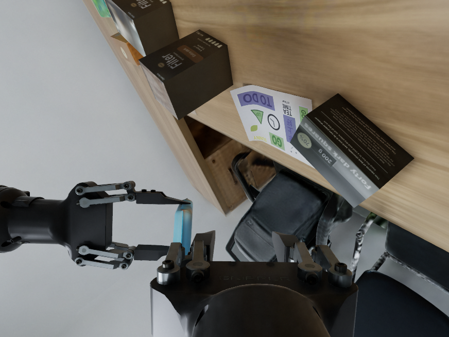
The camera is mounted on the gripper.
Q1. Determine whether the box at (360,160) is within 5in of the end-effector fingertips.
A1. No

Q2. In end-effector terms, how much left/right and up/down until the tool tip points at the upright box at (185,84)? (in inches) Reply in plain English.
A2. Aiming the tool tip at the upright box at (185,84) without moving forward requires 3.8in left and 7.8in up.

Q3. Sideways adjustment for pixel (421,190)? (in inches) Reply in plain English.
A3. The left/right displacement of pixel (421,190) relative to the tool tip is 9.5in right.

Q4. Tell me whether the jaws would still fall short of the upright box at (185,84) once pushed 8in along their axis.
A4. Yes

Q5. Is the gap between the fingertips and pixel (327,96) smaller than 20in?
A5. Yes

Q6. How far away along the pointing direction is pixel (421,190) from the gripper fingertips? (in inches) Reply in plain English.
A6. The approach-axis offset between the TCP and pixel (421,190) is 4.8in.

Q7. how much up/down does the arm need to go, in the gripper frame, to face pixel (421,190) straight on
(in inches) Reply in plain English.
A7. The gripper-frame vertical offset from the gripper line to pixel (421,190) comes out to 0.9in up.

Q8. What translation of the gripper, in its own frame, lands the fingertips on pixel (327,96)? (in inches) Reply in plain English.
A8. Measured from the fingertips in the gripper frame, pixel (327,96) lies 5.0in right, 6.0in up and 6.8in forward.

